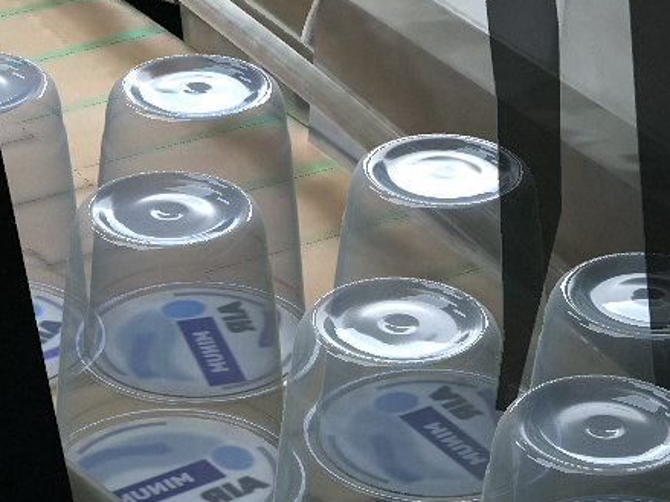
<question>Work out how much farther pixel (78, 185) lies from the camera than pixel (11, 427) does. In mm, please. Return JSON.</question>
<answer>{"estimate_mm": 286}</answer>
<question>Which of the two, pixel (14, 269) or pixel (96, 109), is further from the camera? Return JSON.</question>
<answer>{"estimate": "pixel (96, 109)"}</answer>
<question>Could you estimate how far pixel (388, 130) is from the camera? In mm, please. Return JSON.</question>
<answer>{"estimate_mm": 848}</answer>
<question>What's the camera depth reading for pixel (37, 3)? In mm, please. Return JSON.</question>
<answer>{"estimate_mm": 996}</answer>
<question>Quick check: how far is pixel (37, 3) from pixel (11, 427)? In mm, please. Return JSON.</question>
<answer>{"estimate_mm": 425}</answer>
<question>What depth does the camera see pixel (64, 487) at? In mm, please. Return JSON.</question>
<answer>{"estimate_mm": 605}</answer>
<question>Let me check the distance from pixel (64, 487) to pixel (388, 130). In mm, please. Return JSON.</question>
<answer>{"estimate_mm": 266}</answer>
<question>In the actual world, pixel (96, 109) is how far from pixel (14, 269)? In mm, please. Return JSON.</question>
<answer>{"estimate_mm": 352}</answer>
